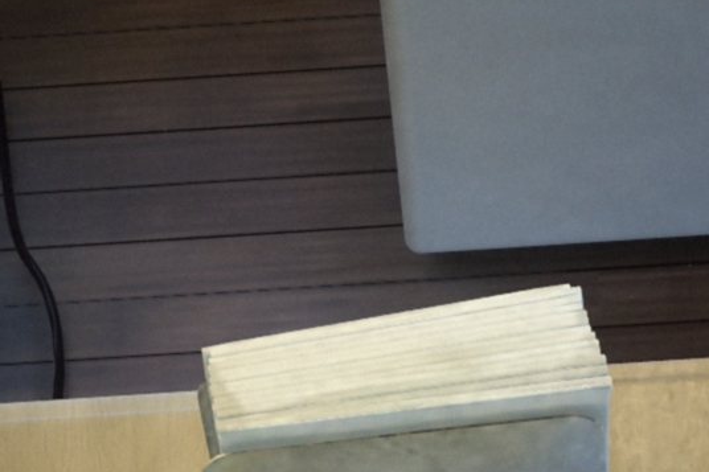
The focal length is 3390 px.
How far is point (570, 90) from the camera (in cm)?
242.5
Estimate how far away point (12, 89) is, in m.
2.798
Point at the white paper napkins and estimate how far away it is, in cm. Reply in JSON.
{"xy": [507, 332], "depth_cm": 125.7}
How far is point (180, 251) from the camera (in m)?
2.681
